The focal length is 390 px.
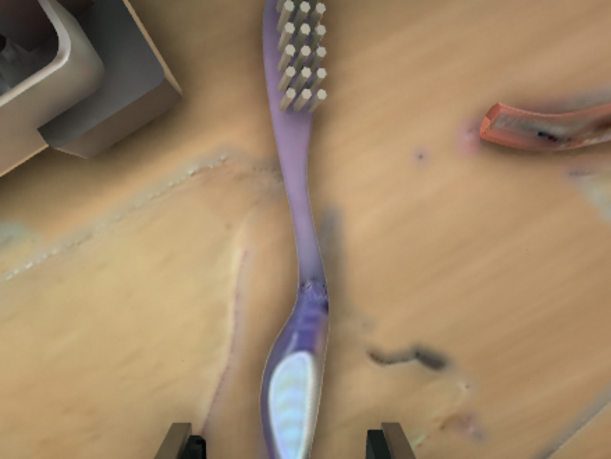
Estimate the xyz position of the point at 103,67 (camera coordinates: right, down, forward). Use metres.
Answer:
(-0.037, -0.029, 0.074)

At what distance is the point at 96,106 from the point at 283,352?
0.06m

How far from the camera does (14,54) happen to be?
0.241 ft

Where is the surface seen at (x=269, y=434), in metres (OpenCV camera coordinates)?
(-0.008, 0.046, 0.082)

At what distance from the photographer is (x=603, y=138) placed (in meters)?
0.09

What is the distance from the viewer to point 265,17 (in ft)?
0.28

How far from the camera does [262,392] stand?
8.3 cm

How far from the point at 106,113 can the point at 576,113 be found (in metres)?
0.10

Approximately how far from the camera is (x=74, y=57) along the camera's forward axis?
64 mm

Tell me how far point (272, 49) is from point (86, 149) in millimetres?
43

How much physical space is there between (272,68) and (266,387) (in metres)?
0.07

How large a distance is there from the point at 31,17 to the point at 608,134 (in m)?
0.11

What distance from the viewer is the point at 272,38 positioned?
8.5 centimetres

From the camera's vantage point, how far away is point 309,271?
8.3cm

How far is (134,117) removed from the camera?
0.08 metres

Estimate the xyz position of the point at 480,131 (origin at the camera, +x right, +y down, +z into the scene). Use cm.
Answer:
(3.9, -2.1, 9.1)

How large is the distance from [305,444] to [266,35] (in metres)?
0.09

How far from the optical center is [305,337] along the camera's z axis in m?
0.08
